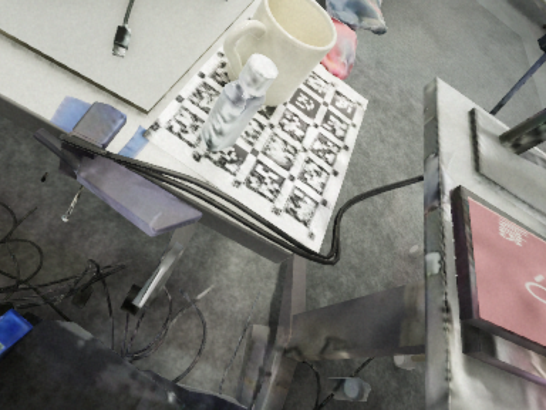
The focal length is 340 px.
**Give me the depth of the point at 9,396. Give it in inches. Leave out the unit.**
22.0

**Work out whether the small bottle located at 229,104 or the black cable located at 127,32 is the more distant one.**
black cable

**Need the farther of the red notebook located at 502,274 and the point at 238,383 from the camera.**
point at 238,383

**What is the distance between the camera and the point at 218,302? Give it in inches. Leave out the unit.**
41.3

